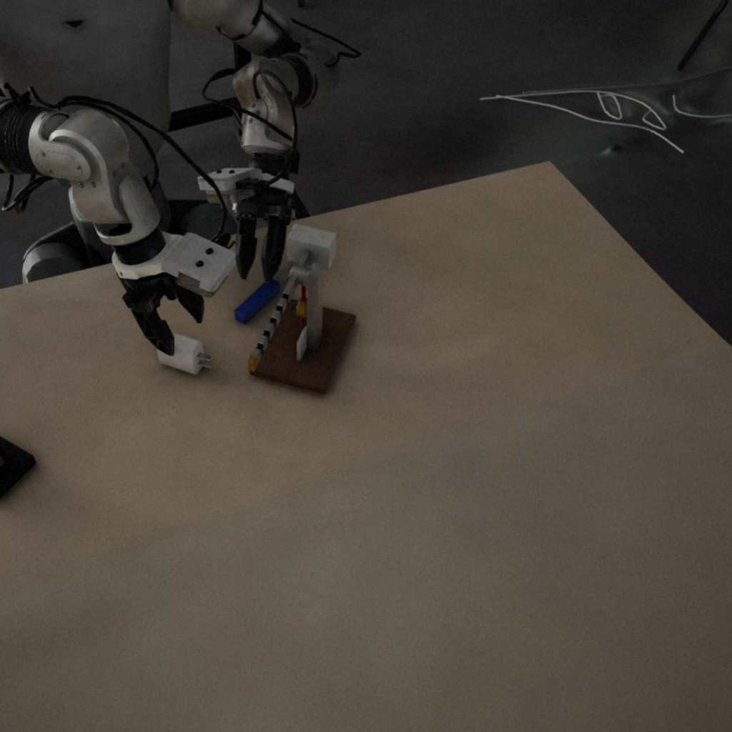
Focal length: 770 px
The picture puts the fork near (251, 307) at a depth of 92 centimeters.
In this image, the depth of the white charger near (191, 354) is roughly 84 centimeters.
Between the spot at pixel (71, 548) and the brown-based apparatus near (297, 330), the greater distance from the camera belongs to the brown-based apparatus near (297, 330).
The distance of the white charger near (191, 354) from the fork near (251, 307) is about 11 centimeters.
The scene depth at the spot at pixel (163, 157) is 240 centimeters.
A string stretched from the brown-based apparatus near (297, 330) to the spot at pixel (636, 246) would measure 166 centimeters.
